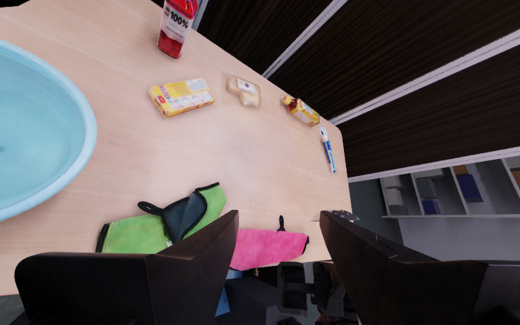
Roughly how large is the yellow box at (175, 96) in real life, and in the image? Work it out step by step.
True size ≈ 15.2 cm
Edge pixels: (155, 103), (208, 87)
Apparent size = √((208 − 155)² + (103 − 87)²) = 55 px
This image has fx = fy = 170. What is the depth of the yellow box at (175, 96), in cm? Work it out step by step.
Depth = focal length × true size ÷ apparent size = 170 × 15.2 ÷ 55 = 47.0 cm
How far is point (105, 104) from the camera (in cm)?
36.0
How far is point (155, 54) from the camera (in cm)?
45.4
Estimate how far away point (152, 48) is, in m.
0.452
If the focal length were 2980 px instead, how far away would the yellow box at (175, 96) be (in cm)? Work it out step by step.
Depth = focal length × true size ÷ apparent size = 2980 × 15.2 ÷ 55 = 823.6 cm
